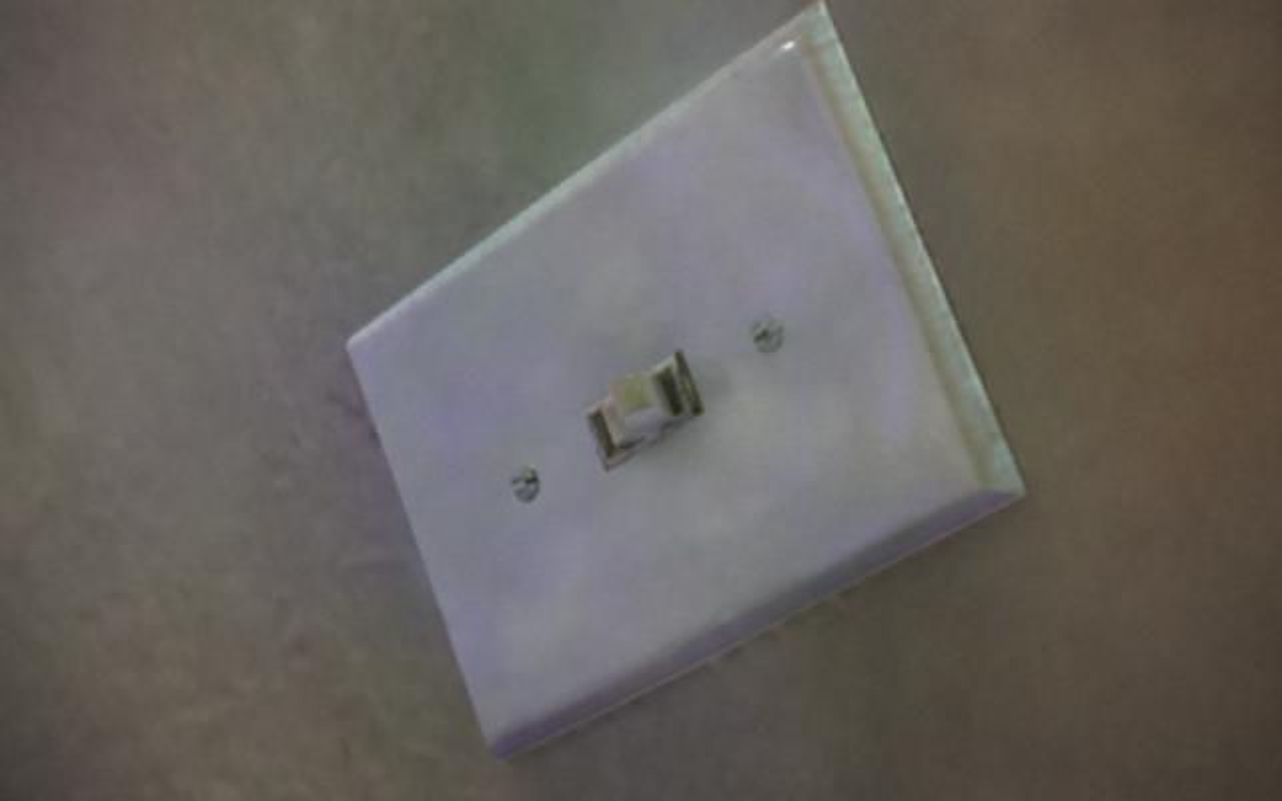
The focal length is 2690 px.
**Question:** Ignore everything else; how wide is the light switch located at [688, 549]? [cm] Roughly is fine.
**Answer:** 8 cm

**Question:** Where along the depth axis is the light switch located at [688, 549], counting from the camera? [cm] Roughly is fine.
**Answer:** 43 cm

